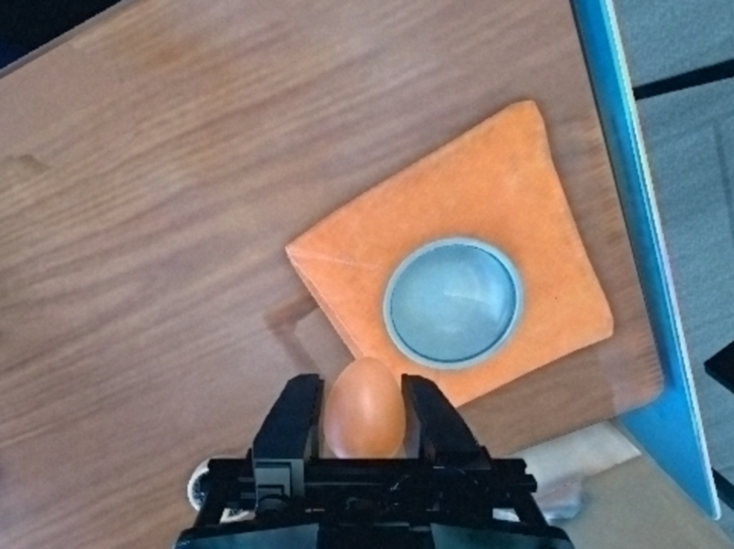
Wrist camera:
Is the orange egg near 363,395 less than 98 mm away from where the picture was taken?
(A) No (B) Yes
A
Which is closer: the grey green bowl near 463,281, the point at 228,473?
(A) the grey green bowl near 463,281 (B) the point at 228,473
B
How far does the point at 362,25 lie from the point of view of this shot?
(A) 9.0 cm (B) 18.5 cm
B
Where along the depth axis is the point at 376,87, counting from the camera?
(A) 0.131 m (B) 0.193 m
B
